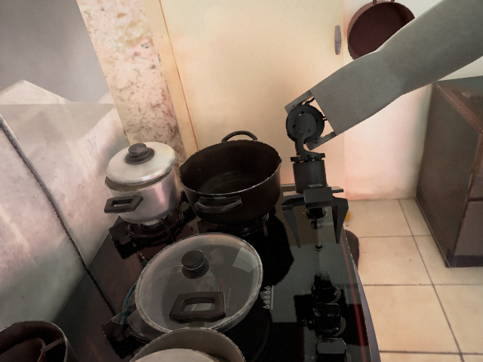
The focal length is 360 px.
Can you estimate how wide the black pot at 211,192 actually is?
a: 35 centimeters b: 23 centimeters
b
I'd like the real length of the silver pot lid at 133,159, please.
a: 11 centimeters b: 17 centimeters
b
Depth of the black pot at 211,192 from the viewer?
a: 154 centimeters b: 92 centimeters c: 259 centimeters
b
